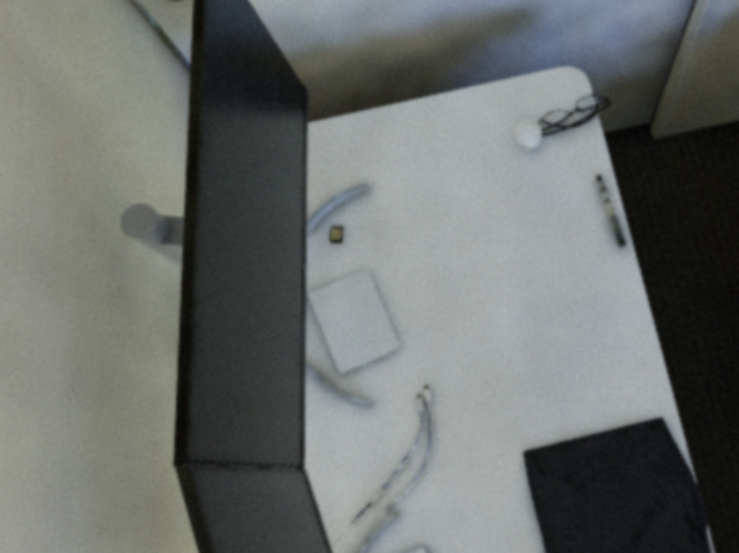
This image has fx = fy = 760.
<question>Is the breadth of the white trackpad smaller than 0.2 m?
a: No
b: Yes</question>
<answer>b</answer>
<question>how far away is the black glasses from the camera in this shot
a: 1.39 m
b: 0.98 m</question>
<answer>a</answer>
